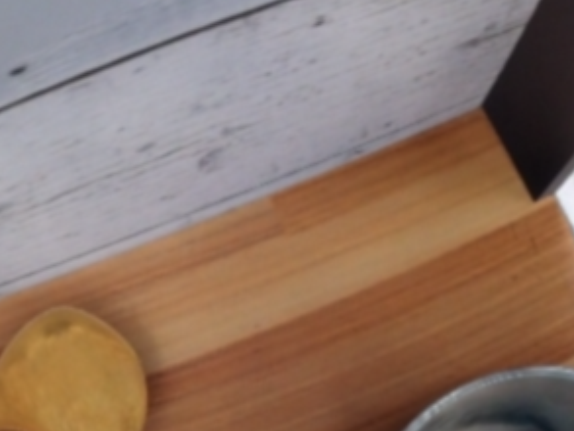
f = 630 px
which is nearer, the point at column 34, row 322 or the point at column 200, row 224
The point at column 34, row 322.
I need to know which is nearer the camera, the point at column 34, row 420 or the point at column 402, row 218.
The point at column 34, row 420.
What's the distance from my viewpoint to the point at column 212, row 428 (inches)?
8.6 inches.
